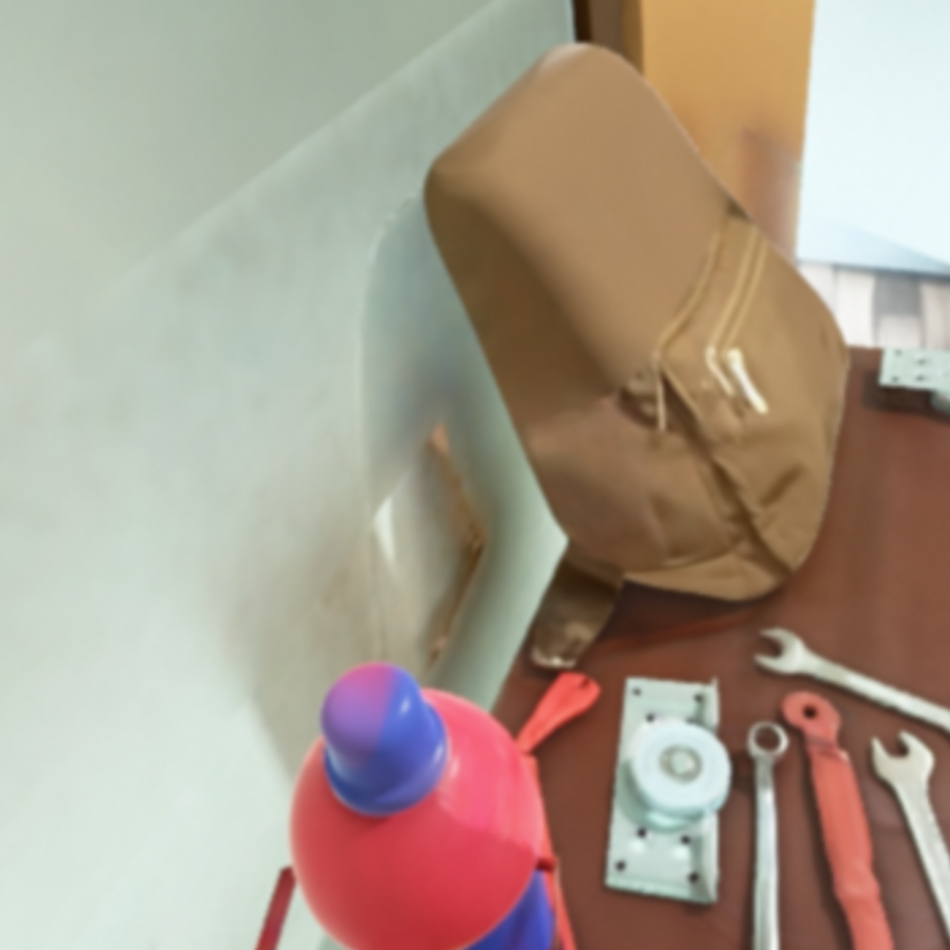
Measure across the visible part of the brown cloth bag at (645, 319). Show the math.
Actual size ≈ 34.9 cm
Edge pixels: (581, 43), (710, 594)
Apparent size = √((710 - 581)² + (594 - 43)²) = 566 px
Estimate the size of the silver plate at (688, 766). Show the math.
Actual size ≈ 11.0 cm
Edge pixels: (659, 895), (682, 684)
Apparent size = √((682 - 659)² + (895 - 684)²) = 212 px
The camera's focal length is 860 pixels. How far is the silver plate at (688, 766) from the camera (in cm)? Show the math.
Depth = focal length · actual size / apparent size = 860 · 11.0 / 212 = 44.6 cm
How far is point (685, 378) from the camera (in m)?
0.484
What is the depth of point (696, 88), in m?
0.844
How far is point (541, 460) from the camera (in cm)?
49.9
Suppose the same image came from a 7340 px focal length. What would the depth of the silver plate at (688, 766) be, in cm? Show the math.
Depth = focal length · actual size / apparent size = 7340 · 11.0 / 212 = 380.8 cm
